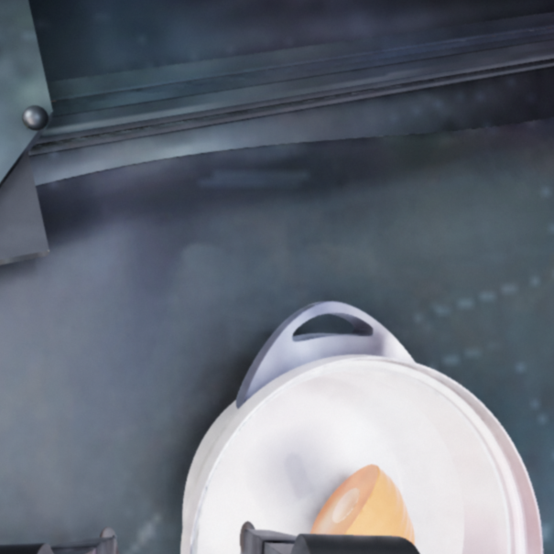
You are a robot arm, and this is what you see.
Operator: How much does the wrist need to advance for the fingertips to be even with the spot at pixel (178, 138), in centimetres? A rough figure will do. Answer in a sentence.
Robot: The spot at pixel (178, 138) lies ahead of the gripper tips, along the gripper axis, by 6 centimeters.
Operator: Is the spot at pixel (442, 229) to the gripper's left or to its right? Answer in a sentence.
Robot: Horizontally, the spot at pixel (442, 229) is offset from the gripper to the right.
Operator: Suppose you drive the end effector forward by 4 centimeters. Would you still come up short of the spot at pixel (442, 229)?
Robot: Yes.
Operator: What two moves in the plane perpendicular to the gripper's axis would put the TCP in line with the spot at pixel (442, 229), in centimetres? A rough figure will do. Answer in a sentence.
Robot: To center the spot at pixel (442, 229) on the tool axis, the gripper moves 12 centimeters to the right and 11 centimeters up.
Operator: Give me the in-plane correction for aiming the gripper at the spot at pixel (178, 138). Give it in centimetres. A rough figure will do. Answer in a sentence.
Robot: Centering the claw on the spot at pixel (178, 138) means moving it 0 centimeters to the left and 14 centimeters up.
